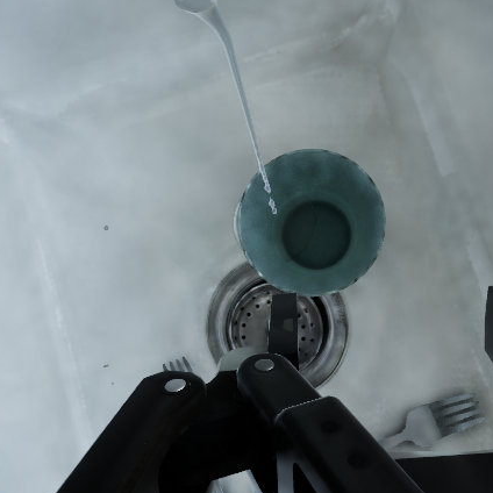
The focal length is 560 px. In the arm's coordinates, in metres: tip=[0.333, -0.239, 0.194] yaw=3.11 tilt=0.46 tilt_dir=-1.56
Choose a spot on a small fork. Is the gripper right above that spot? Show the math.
Small fork: pixel (427, 435)
Where the gripper would land: (335, 318)
Gap right in the picture ≈ 0.065 m
Gap up in the picture ≈ -0.091 m
Picture right, in the arm's axes = (cos(yaw), sin(yaw)) = (cos(3.11), sin(3.11)) = (-1.000, 0.032)
Picture up, in the arm's axes = (-sin(yaw), cos(yaw)) = (-0.032, -1.000)
Move = gap right × picture right + gap up × picture up = 0.065 × (-1.000, 0.032) + (-0.091) × (-0.032, -1.000) = (-0.062, 0.093) m
New position = tip + move = (0.333, -0.239) + (-0.062, 0.093) = (0.271, -0.146) m
Length of the move = √((-0.062)² + 0.093²) = 0.112 m
Lined up (within 0.02 m)? 0.112 ≥ 0.02, so no
